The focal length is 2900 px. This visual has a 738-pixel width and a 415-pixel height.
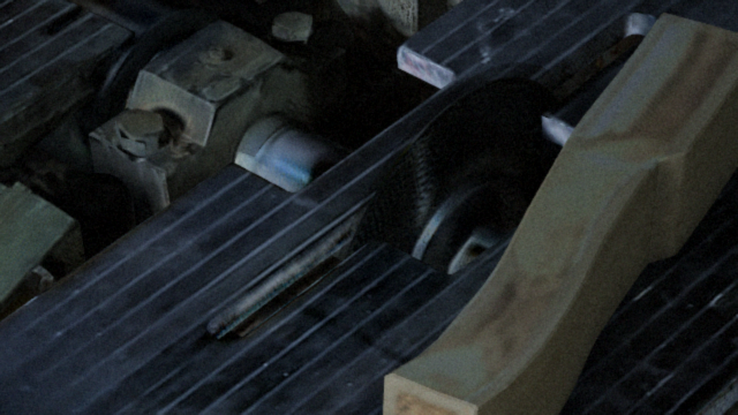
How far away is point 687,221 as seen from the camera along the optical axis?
4.008 ft

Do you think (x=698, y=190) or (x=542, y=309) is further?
(x=698, y=190)

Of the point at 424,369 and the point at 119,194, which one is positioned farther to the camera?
the point at 119,194

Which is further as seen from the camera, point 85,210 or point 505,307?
point 85,210

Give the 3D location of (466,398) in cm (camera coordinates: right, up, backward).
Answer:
(3.6, -7.1, -107.5)

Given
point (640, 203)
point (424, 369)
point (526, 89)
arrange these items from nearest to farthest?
point (424, 369) → point (640, 203) → point (526, 89)

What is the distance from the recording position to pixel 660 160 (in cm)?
118.6

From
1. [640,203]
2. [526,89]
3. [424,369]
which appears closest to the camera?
[424,369]

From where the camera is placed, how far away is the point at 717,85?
4.018 feet

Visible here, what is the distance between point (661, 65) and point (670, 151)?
0.060 m

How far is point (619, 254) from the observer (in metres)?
1.172

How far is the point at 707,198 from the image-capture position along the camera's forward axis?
4.064ft

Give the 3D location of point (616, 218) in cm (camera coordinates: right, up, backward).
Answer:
(9.8, -0.4, -115.5)

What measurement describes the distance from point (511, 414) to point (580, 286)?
62 millimetres

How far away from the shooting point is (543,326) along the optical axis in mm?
1104

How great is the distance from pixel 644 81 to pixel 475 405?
21.4cm

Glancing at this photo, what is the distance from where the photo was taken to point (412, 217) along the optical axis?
1257 millimetres

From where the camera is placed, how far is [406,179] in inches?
48.85

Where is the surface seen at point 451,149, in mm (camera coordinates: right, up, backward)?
(36, 25, -1260)

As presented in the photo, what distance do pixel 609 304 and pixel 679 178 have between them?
2.44 inches

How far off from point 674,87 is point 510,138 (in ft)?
0.329

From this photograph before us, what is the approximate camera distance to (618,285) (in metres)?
1.184

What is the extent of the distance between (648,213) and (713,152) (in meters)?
0.050
